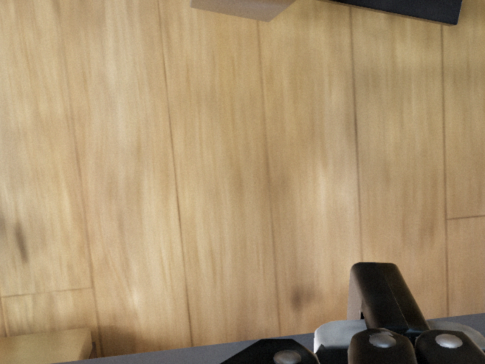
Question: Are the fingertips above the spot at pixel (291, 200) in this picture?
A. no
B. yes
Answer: A. no

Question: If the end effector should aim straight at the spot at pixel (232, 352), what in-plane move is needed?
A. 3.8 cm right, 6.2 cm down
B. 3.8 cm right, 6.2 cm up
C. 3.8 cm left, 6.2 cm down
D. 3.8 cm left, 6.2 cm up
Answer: C. 3.8 cm left, 6.2 cm down

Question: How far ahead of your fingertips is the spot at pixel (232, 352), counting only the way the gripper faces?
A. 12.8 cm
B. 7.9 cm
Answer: B. 7.9 cm

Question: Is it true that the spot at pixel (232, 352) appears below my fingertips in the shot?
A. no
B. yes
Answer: B. yes

